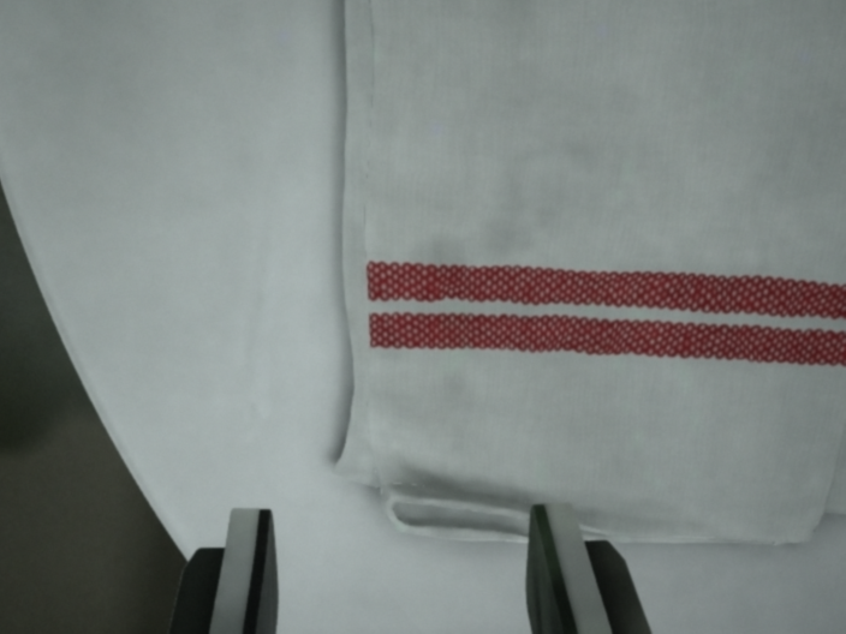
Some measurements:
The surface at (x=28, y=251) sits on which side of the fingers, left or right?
left

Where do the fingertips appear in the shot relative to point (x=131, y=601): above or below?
above

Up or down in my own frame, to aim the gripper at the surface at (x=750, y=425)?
down

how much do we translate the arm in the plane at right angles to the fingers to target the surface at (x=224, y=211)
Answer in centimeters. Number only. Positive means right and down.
(-4.7, -1.6)

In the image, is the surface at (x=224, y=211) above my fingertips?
yep

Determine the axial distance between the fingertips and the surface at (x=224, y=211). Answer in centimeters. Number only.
12.0

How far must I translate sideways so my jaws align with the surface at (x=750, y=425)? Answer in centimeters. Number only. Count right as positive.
+10.2

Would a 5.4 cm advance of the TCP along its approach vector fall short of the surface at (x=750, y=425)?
yep

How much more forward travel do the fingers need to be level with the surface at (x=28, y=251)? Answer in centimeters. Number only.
12.0

